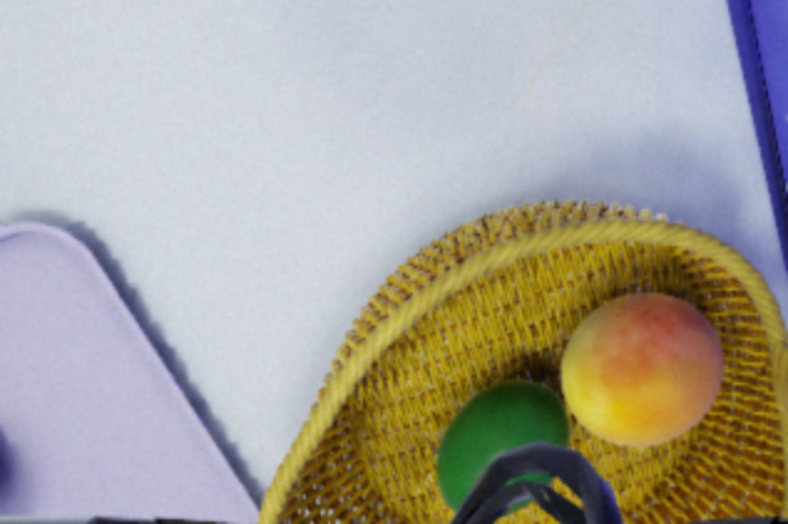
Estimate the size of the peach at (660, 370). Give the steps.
Real size ≈ 7.2 cm
Endpoints: (561, 370), (723, 370)
Size in pixels = 723 - 561 = 162 px
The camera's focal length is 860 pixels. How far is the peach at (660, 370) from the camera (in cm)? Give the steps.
Distance = focal length × real size / size in pixels = 860 × 7.2 / 162 = 38.2 cm
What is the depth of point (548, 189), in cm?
41.3
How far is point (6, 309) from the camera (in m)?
0.39
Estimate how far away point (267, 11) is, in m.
0.36
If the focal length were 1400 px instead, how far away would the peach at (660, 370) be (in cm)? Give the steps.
Distance = focal length × real size / size in pixels = 1400 × 7.2 / 162 = 62.2 cm
